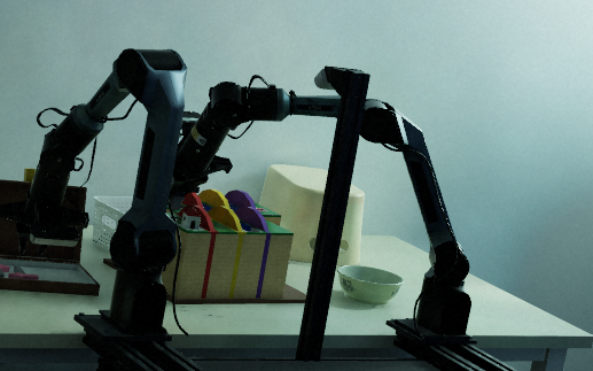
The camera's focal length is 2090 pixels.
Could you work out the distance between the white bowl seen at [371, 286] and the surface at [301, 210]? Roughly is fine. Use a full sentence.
Between the white bowl seen at [371, 286] and the surface at [301, 210], the distance is 1 foot.

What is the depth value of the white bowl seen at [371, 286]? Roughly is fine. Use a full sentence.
Seen from the camera, the white bowl seen at [371, 286] lies at a depth of 13 feet.

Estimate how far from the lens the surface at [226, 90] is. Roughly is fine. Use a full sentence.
The distance between the lens and the surface at [226, 90] is 12 feet.

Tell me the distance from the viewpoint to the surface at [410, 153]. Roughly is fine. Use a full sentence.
The distance between the lens and the surface at [410, 153] is 12 feet.

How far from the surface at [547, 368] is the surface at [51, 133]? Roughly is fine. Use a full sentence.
Taking depth into account, the surface at [51, 133] and the surface at [547, 368] are 4 feet apart.

